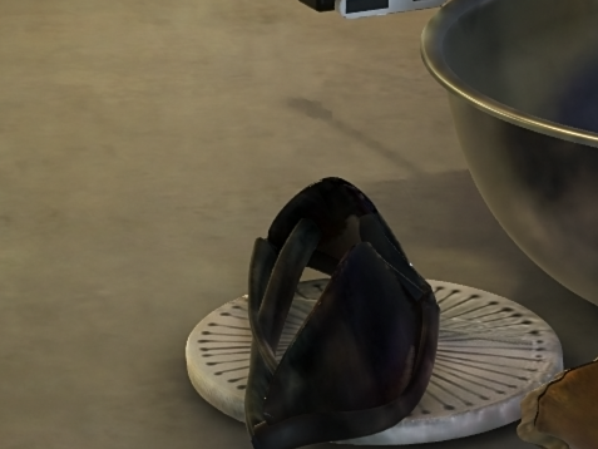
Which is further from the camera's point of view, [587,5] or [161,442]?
[587,5]

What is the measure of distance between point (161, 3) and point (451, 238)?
262 millimetres

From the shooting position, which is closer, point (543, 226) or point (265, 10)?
point (543, 226)

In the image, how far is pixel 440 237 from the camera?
1045 millimetres

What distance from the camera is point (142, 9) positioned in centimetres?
126.2

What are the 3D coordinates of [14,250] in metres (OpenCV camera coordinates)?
(-0.086, 0.008, 1.035)

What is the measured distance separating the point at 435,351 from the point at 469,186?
0.567 feet

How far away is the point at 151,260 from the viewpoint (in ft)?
3.369

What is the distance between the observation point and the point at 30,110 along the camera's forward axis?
3.790ft

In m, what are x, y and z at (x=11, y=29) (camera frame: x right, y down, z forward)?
(-0.104, -0.071, 1.240)

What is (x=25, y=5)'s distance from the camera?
4.156 feet

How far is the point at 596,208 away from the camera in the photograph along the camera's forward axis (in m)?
0.923

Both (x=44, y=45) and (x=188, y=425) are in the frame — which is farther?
(x=44, y=45)

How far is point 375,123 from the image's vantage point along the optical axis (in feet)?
3.751

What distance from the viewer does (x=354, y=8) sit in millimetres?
1062

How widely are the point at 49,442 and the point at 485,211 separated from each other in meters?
0.213

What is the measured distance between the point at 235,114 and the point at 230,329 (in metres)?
0.208
